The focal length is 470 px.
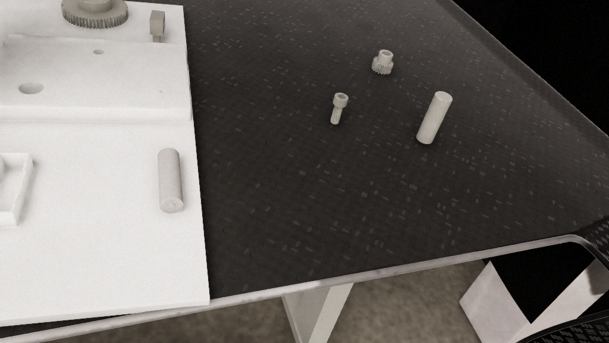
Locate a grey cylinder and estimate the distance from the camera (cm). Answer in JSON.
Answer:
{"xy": [170, 189], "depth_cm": 31.0}

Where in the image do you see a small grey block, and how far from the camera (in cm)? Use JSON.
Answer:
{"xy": [157, 18], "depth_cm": 45.1}

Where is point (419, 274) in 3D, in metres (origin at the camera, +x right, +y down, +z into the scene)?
(0.330, 0.296, 1.339)

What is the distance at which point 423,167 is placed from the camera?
41.4 cm

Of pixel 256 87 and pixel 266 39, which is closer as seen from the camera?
pixel 256 87

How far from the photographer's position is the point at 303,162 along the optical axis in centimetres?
38.9

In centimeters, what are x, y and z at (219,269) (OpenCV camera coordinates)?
(-5.4, 6.2, 29.8)

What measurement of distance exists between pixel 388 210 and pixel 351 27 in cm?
31.3

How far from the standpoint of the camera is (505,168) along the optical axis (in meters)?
0.436

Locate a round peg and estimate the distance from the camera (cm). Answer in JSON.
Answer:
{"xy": [439, 111], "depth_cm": 41.3}

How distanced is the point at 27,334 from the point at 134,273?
60mm

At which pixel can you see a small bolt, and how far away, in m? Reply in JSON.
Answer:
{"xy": [335, 117], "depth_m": 0.429}

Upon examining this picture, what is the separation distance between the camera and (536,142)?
0.481 metres

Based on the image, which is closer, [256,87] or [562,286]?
[256,87]

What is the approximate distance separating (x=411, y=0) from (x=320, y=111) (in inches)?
14.05

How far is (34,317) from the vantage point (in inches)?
9.73

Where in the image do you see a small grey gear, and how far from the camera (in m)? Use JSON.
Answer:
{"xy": [385, 61], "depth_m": 0.513}

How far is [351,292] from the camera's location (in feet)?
4.109

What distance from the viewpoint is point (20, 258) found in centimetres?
27.0

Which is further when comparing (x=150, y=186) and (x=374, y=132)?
(x=374, y=132)

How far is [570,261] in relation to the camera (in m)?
0.578

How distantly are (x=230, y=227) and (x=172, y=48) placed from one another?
0.206 m
